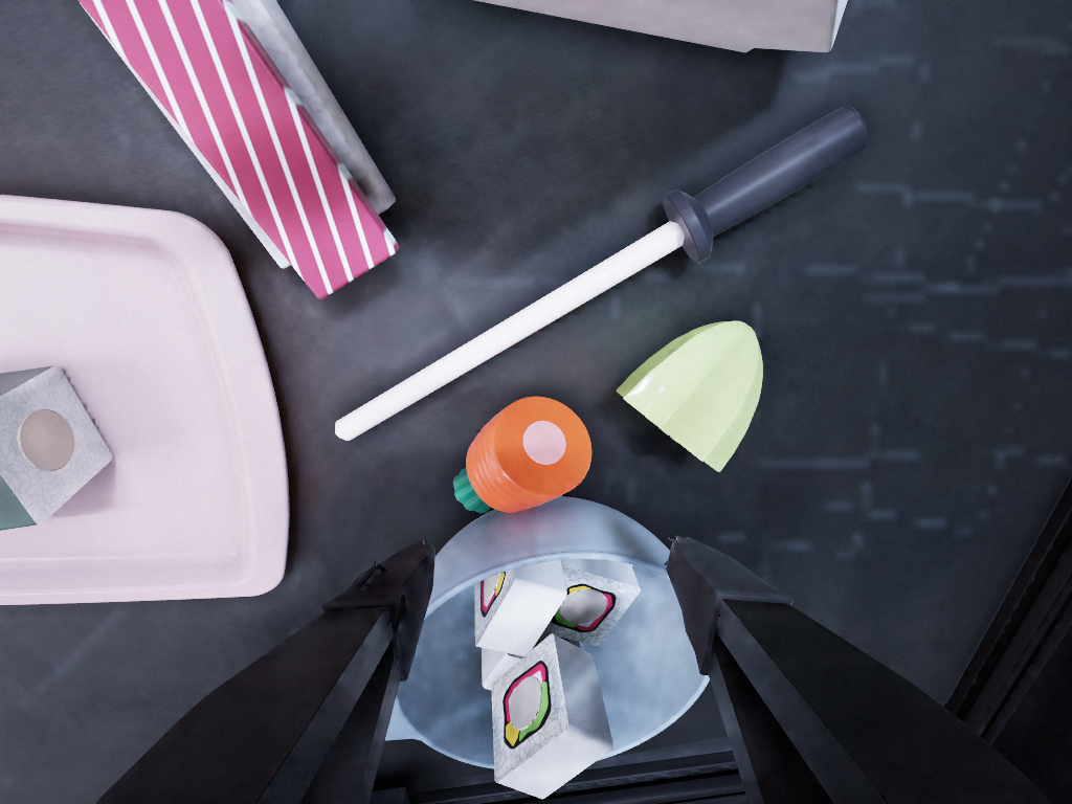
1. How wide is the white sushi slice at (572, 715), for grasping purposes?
4.2 cm
